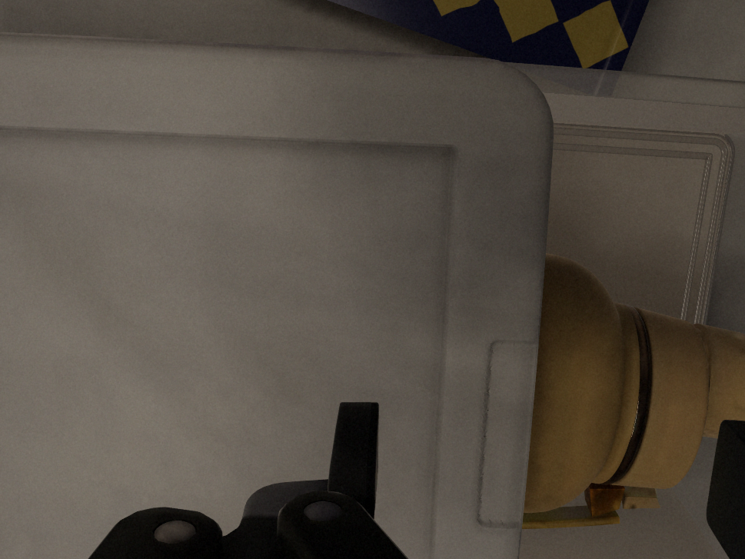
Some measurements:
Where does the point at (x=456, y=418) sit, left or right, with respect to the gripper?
Left.

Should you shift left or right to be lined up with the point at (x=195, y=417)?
Left.

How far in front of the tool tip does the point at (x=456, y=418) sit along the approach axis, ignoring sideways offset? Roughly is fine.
About 7cm.

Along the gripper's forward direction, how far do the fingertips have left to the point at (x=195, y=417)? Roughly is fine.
About 8cm.

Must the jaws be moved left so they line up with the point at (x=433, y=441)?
Yes.

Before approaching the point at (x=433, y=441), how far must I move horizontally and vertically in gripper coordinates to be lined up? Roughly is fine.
2cm to the left / 4cm down.

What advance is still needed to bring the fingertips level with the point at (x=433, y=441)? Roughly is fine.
About 7cm.

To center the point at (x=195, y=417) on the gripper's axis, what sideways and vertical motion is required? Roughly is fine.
8cm to the left / 3cm down.

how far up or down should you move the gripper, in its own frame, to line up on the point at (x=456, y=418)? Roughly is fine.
3cm down.

